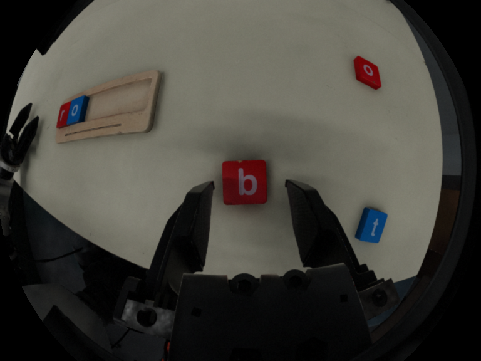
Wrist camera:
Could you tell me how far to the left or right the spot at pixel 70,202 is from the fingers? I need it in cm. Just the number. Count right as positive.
-22
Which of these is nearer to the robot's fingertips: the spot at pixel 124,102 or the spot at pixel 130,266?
spot at pixel 124,102
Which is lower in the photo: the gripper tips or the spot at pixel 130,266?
the spot at pixel 130,266
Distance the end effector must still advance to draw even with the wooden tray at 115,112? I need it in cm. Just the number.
6
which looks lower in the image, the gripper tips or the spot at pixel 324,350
the spot at pixel 324,350
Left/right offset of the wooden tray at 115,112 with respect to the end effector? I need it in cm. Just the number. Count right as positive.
-13
